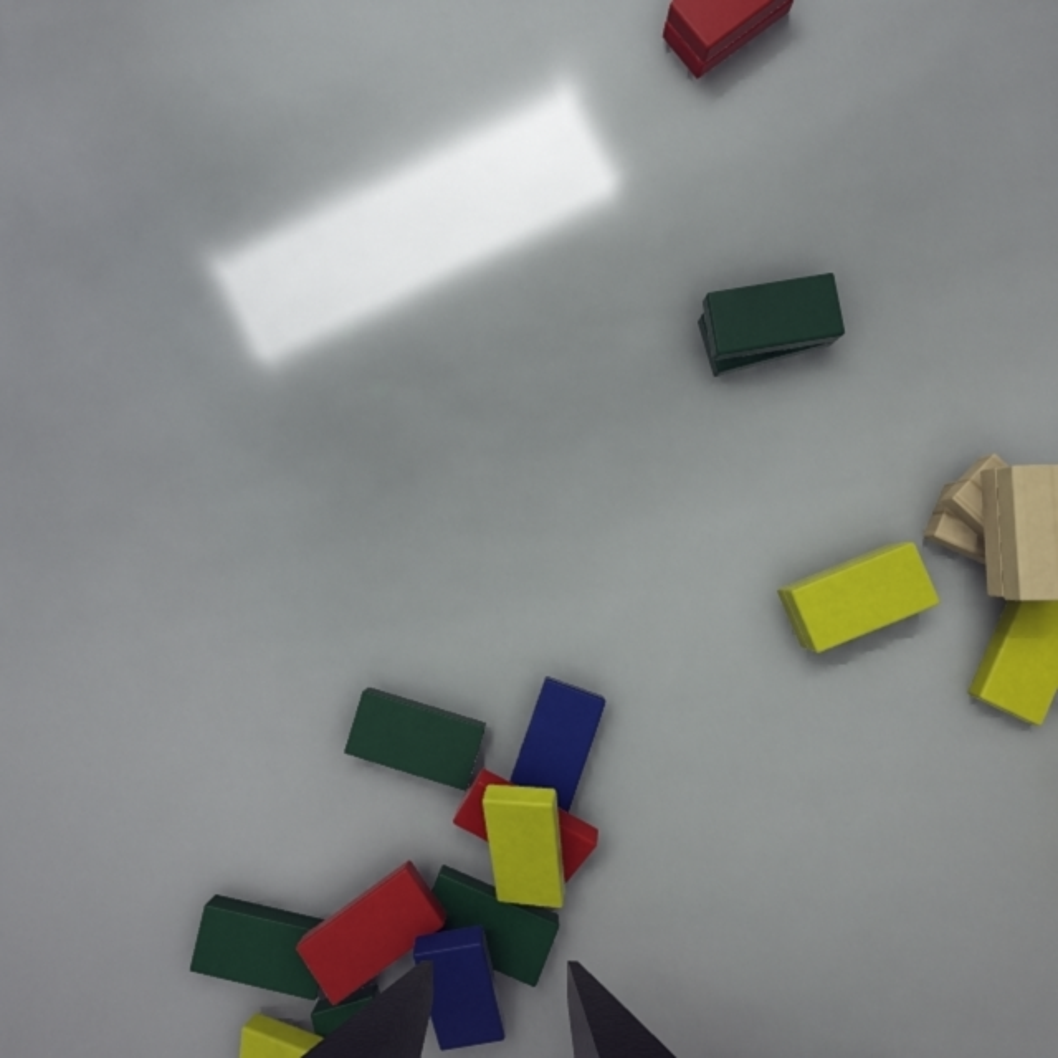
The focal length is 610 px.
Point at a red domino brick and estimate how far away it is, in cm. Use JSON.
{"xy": [341, 946], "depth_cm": 18.8}
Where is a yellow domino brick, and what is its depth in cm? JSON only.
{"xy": [873, 592], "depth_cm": 19.2}
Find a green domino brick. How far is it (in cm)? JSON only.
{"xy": [405, 749], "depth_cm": 19.9}
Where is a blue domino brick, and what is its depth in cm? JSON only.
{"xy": [476, 1015], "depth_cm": 18.9}
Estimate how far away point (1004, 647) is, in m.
0.197
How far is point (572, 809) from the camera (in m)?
0.204
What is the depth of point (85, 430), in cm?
21.6
